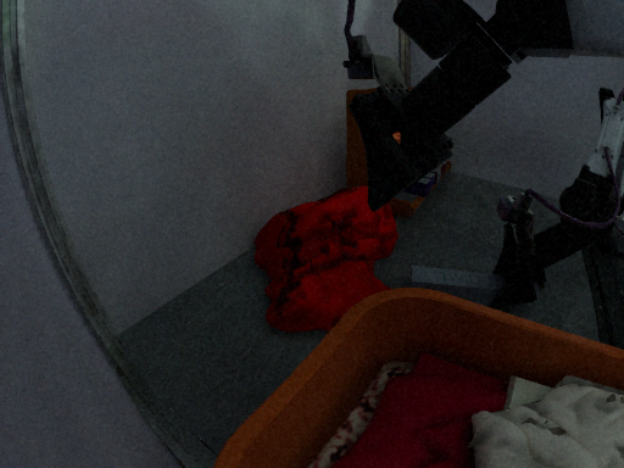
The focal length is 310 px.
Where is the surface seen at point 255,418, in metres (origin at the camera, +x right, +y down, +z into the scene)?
(-0.035, 0.115, 0.165)

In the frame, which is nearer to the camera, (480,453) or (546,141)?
(480,453)

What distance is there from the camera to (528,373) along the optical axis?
0.721 feet

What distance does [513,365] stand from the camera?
22.7 centimetres

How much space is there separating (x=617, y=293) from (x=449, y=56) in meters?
0.62

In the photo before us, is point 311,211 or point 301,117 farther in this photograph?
point 301,117

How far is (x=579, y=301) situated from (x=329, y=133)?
71.0cm

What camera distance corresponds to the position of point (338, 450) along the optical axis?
0.20 metres

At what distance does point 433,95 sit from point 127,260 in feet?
1.54

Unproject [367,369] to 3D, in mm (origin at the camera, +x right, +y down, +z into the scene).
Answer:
(58, 143, 296)

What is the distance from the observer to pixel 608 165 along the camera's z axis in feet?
1.05

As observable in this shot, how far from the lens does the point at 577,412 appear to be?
0.499 ft

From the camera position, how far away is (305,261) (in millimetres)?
498

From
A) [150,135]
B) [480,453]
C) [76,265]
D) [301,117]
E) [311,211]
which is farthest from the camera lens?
[301,117]

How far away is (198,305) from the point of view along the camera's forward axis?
0.49 m

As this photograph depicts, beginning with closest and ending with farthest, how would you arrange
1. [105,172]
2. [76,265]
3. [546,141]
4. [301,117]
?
[76,265]
[105,172]
[301,117]
[546,141]

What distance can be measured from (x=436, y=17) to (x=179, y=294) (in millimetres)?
554

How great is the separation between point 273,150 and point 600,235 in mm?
873

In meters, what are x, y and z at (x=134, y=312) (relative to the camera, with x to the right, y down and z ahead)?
(-0.301, 0.134, 0.448)

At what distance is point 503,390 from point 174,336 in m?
0.44

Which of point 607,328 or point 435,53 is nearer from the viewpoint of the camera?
point 435,53

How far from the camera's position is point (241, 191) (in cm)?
59.0

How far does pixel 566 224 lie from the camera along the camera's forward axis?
1.092 ft
